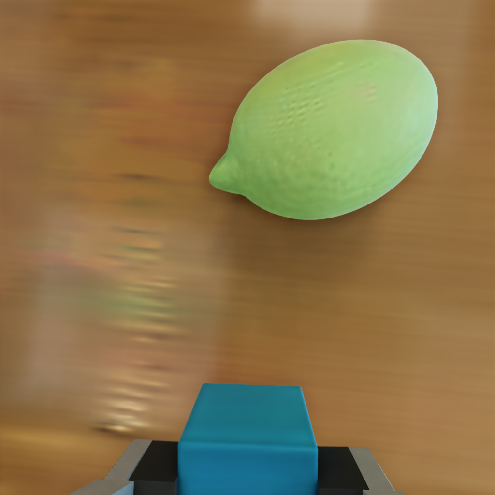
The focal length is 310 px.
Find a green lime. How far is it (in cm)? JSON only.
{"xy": [334, 122], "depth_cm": 6.8}
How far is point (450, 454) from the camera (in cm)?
11.7
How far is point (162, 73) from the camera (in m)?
0.115
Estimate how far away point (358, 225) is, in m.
0.114
